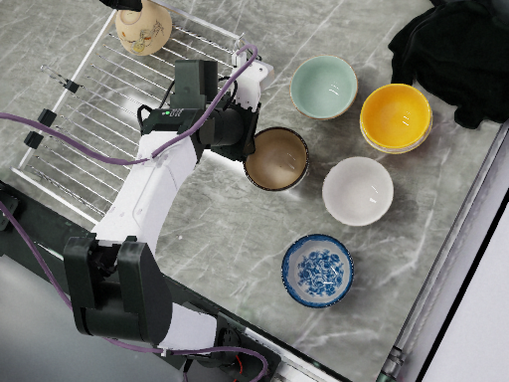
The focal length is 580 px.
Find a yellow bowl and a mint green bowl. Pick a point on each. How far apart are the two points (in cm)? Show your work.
Yellow bowl: at (400, 112), depth: about 99.4 cm
Mint green bowl: at (322, 92), depth: about 105.5 cm
Gap across the image: about 13.4 cm
Depth gap = 105.5 - 99.4 = 6.1 cm
Total distance = sqrt(gap across the image^2 + depth gap^2) = sqrt(13.4^2 + 6.1^2) = 14.7 cm
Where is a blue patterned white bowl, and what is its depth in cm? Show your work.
Position in the image: (326, 260)
Opposite edges: (318, 234), (318, 308)
Size in pixels = 308 - 234 = 74 px
Real size: about 11.9 cm
Distance from the camera = focal length * real size / size in pixels = 580 * 11.9 / 74 = 93.3 cm
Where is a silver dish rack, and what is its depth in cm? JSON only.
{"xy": [44, 116], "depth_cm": 111.9}
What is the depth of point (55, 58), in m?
1.25
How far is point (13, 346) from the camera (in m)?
1.12
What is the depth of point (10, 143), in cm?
123.1
